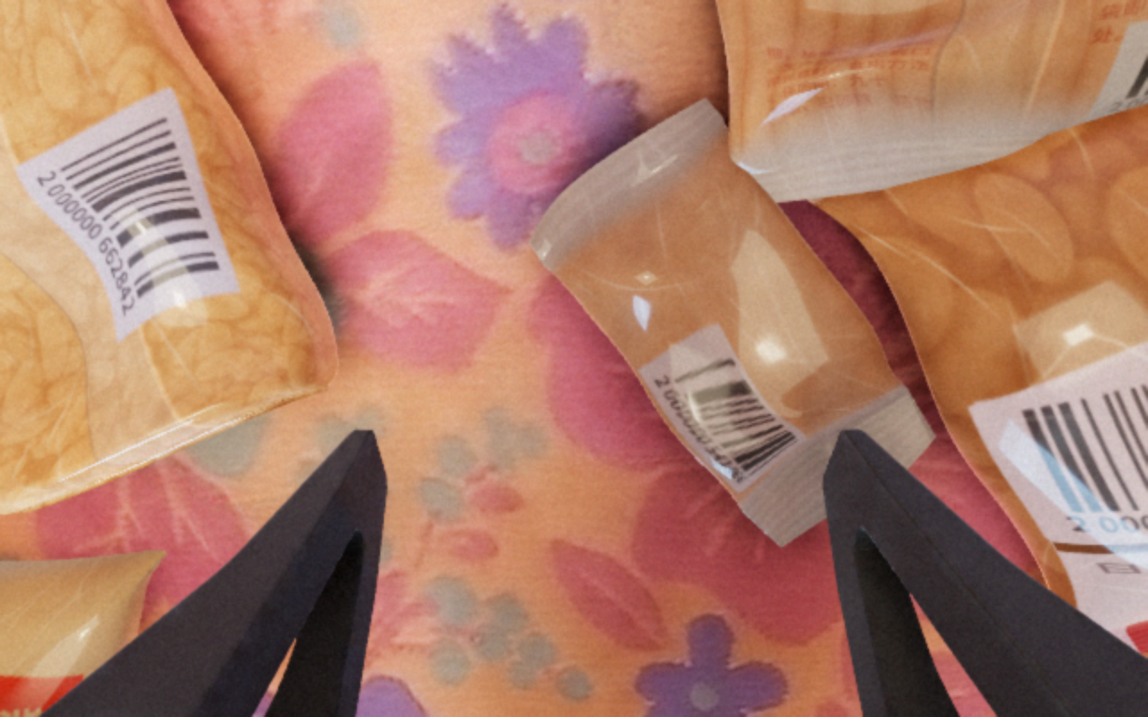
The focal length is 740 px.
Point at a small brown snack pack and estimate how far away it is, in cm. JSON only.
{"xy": [739, 309], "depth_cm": 13.6}
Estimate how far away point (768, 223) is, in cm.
13.2
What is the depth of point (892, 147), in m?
0.126
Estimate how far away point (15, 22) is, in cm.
11.6
